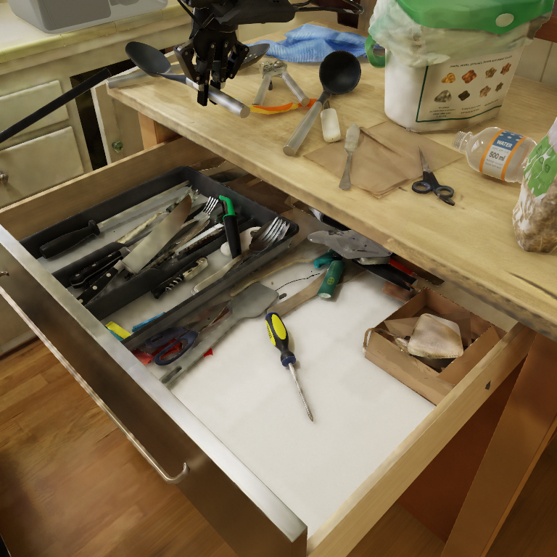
distance from camera to the brown paper located at [384, 149]: 93.4 centimeters
3D dist the point at [502, 362] to the point at [492, 314]: 15.8 centimeters
far object the kitchen drawer located at [19, 174] vs the kitchen utensil located at [150, 55]: the kitchen drawer
the point at [319, 415] z-depth: 76.4 centimeters
far object the point at [502, 362] vs the point at [312, 85]: the point at [312, 85]
measured depth of the point at [458, 156]: 91.6 centimeters
